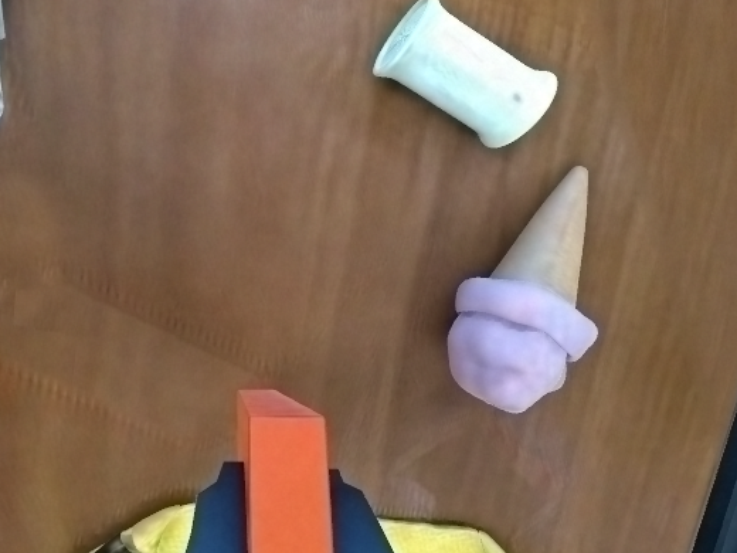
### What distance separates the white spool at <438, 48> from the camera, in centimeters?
15

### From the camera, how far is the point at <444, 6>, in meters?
0.17

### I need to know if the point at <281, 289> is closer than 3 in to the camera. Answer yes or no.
no

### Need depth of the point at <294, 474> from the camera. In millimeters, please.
81

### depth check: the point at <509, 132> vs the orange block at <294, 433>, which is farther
point at <509, 132>

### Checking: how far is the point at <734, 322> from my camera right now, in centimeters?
25

